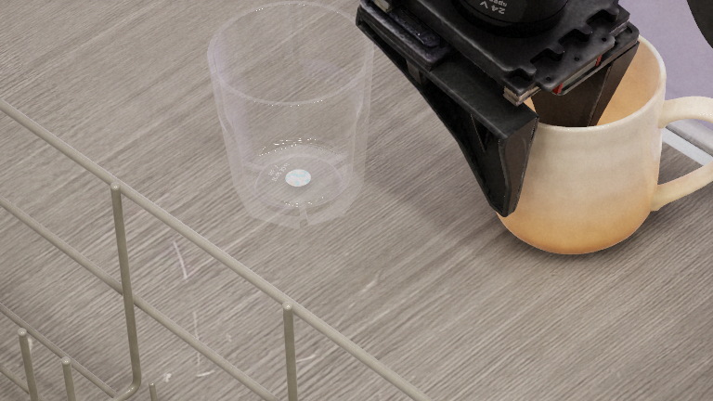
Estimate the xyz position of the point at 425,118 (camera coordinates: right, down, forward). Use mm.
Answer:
(37, -44, 1506)

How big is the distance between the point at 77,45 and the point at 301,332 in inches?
10.32

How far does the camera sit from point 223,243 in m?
1.438

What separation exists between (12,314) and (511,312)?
24.5cm

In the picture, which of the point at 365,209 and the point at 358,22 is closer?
the point at 358,22

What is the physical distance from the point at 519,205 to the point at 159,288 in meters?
0.185

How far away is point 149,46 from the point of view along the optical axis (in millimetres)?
1558

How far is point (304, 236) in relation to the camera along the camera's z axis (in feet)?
4.726

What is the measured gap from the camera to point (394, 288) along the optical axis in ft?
4.626

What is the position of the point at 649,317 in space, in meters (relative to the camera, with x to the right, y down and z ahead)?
(0.144, 0.058, 1.389)

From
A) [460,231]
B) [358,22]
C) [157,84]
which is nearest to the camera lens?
[358,22]

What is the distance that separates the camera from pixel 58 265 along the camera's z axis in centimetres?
143.1

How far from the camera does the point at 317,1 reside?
5.195 feet

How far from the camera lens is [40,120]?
1.515 m

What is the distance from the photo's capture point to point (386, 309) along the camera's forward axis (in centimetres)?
139.9

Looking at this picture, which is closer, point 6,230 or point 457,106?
point 457,106

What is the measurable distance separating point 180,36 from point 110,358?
25.0 centimetres
